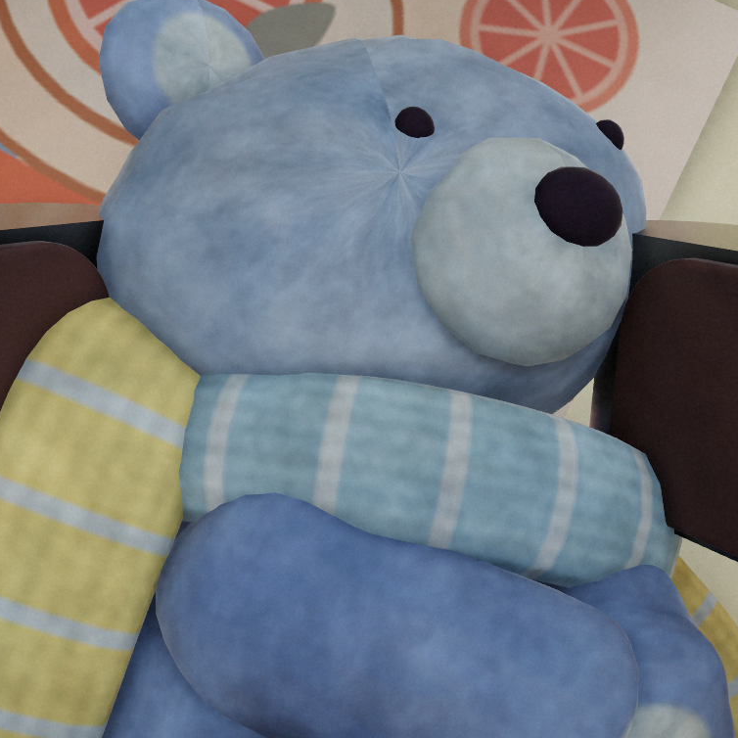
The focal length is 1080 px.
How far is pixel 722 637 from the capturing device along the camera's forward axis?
0.16 metres

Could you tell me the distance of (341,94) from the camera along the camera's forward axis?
11.4 centimetres

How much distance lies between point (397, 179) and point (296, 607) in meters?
0.04

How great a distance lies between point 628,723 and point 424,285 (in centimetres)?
4.7

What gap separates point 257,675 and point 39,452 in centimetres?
3.2

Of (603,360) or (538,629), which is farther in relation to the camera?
(603,360)

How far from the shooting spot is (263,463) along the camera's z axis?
0.11 metres

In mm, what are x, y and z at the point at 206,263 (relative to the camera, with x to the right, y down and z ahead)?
(-17, -11, 113)

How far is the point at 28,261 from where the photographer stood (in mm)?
110

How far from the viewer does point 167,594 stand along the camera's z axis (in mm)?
110

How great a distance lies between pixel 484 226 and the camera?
0.11 metres

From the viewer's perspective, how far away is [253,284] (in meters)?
0.11

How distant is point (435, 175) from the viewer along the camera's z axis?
0.11 metres

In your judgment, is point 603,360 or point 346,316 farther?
point 603,360

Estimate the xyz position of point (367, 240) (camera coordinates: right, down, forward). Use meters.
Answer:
(0.000, -0.013, 0.110)

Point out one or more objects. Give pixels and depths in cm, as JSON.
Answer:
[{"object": "blue stuffed animal", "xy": [253, 595], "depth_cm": 10.3}]

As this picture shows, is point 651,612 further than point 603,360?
No
